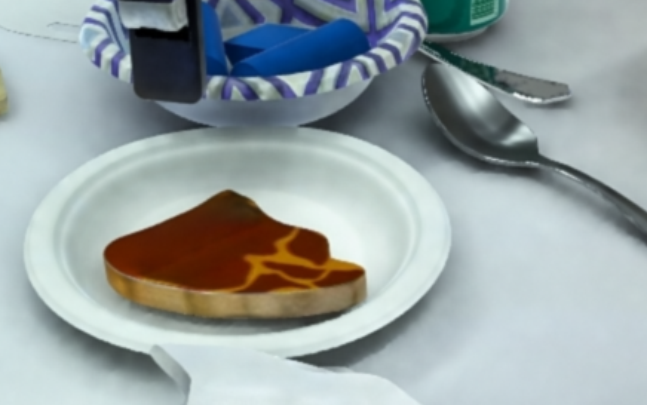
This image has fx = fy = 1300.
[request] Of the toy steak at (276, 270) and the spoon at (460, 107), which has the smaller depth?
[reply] the toy steak
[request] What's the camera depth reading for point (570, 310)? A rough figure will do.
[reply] 18 inches
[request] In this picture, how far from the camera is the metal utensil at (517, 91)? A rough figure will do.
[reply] 23 inches
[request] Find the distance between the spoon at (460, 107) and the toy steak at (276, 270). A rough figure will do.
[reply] 6 inches
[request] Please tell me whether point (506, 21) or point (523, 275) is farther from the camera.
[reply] point (506, 21)
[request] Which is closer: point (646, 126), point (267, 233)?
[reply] point (267, 233)
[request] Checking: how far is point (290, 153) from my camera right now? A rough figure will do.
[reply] 20 inches
